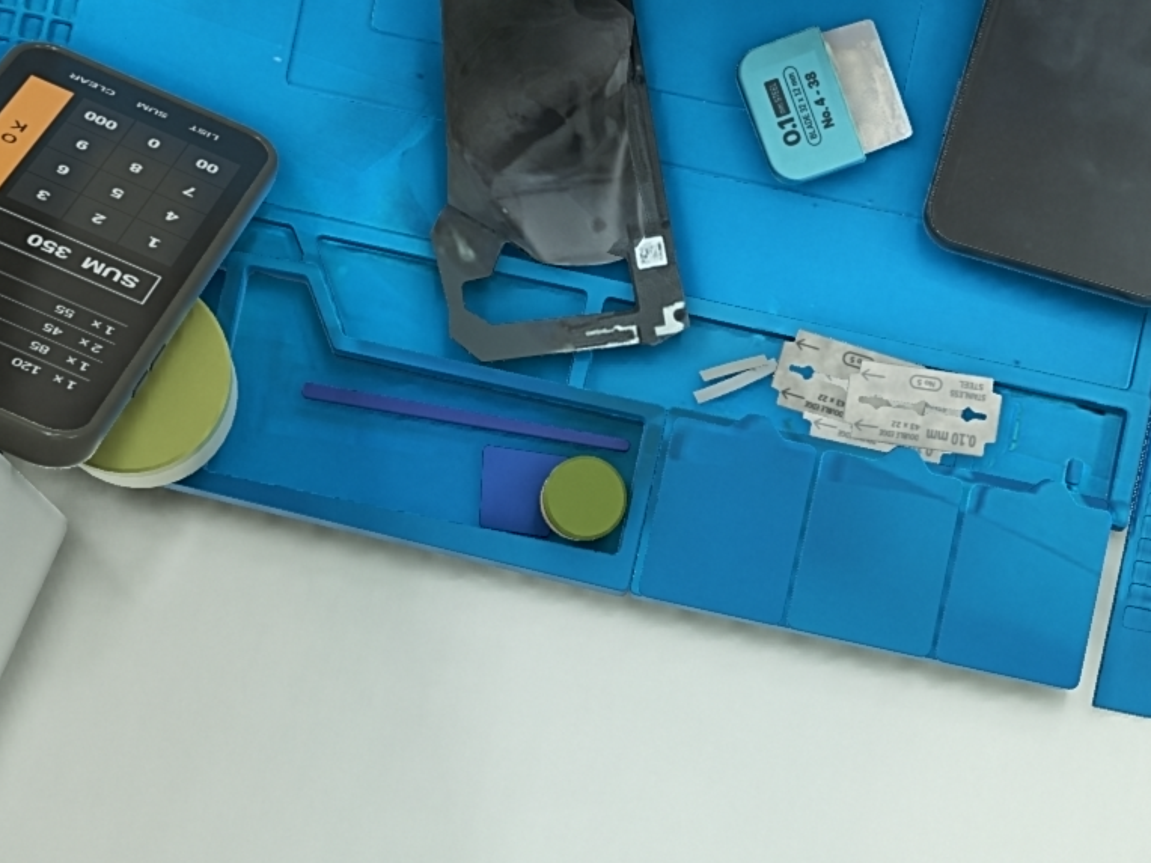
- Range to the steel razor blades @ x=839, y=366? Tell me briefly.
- From the lens, the steel razor blades @ x=839, y=366 is about 95.6 centimetres away.
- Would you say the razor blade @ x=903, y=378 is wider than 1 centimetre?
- yes
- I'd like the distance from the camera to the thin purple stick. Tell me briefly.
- The range from the camera to the thin purple stick is 95.3 centimetres.
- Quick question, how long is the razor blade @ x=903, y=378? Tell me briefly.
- In the real world, the longest dimension of the razor blade @ x=903, y=378 is about 4.3 centimetres.
